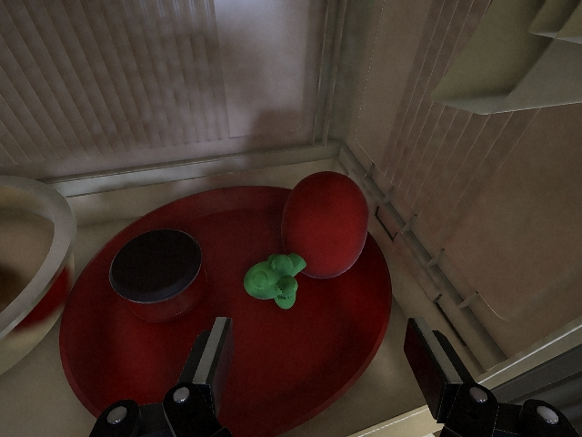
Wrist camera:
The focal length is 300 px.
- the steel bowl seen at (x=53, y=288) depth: 21.2 centimeters
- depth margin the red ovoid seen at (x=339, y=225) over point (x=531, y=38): 20.0 centimeters
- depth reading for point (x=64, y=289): 22.6 centimeters
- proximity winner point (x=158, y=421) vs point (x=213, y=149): point (x=158, y=421)
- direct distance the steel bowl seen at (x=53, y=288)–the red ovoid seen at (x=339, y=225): 20.8 centimeters
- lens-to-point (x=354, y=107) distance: 31.2 centimeters
